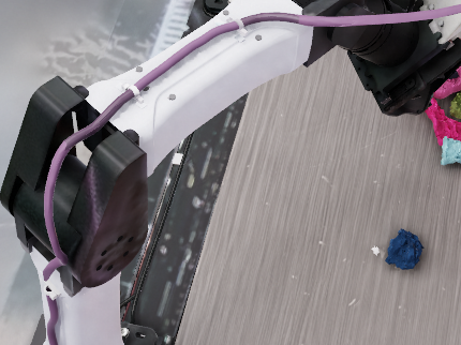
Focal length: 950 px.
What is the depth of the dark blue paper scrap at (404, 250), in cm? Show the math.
Actual size ~ 4.1 cm
Opposite edges: (398, 267), (411, 233)
Apparent size = sqrt((411 - 398)**2 + (267 - 233)**2) = 36 px
Distance from the camera = focal length * actual size / apparent size = 950 * 4.1 / 36 = 108.2 cm
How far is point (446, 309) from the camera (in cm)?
101.4
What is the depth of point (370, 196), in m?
1.084
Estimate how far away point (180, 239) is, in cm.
108.2
